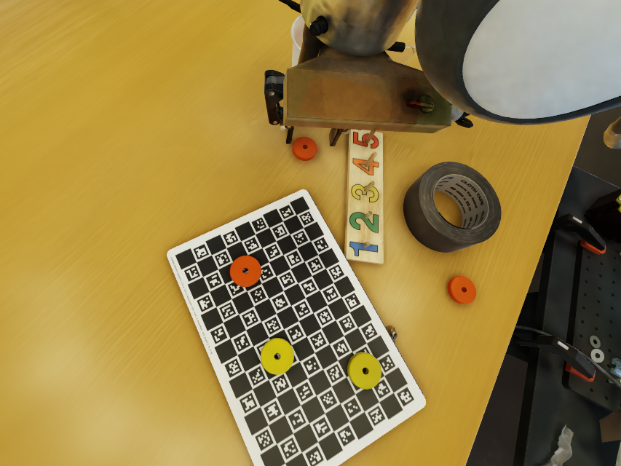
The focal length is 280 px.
The orange disc seen at 252,277 from the spot at 338,274, distance, in inches? Leave out the unit.
4
how far away is the spot at 295,336 from the camera in this shot
In inches, please. Leave out the unit.
13
How far is the yellow disc seen at 287,361 from the wooden number puzzle seen at 369,218, in inches? Leave out the unit.
8
